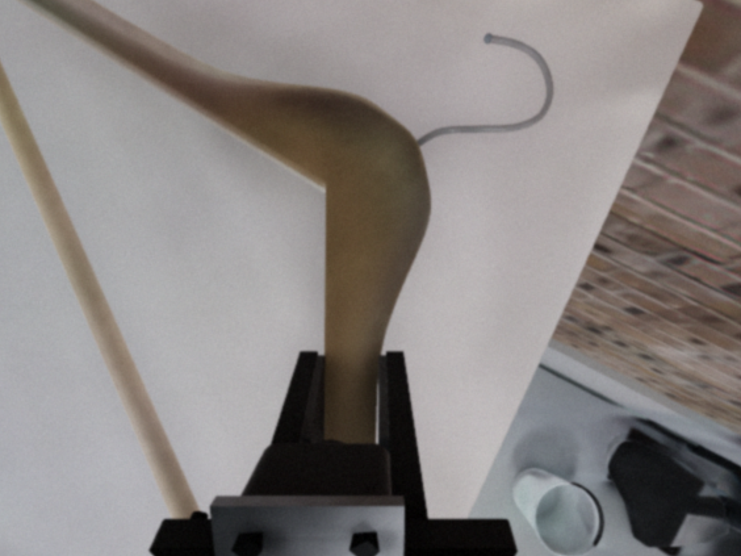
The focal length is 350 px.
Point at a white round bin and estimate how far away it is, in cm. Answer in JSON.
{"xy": [580, 526], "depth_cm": 142.3}
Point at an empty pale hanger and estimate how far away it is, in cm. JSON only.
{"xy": [350, 162], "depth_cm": 14.6}
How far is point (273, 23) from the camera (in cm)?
21.9
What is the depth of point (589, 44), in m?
0.22
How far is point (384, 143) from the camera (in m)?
0.15
